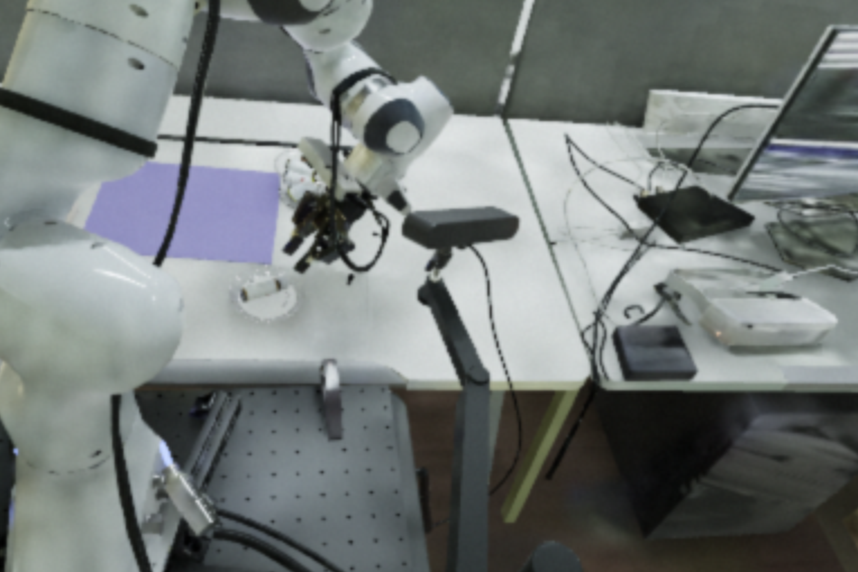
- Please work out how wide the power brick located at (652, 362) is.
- 12.2 cm
